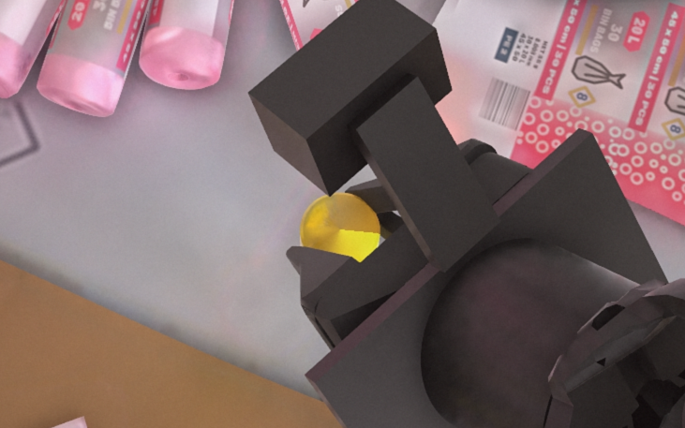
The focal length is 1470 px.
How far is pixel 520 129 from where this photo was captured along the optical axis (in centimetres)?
52.0

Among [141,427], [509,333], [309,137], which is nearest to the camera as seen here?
[309,137]

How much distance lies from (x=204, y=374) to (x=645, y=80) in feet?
0.62

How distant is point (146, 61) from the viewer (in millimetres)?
514

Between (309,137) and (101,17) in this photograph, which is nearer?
(309,137)

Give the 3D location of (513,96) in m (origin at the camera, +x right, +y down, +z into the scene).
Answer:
(0.061, -0.042, 0.522)

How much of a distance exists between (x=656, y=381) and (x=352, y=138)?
9.4 centimetres

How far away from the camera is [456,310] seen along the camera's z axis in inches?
14.94

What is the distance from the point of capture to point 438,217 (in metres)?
0.36

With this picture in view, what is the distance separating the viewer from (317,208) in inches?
18.56

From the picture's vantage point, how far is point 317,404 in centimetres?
49.1

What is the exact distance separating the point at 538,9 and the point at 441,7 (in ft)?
0.12

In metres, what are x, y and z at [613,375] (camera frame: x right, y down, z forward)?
(0.062, 0.037, 0.335)

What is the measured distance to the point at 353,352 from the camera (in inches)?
14.90

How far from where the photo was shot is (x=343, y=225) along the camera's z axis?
1.541ft

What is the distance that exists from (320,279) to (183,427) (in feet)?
0.34

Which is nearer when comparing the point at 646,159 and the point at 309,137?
the point at 309,137

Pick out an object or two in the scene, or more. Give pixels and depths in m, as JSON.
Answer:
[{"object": "labelled roll", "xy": [190, 14], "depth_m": 0.513}]
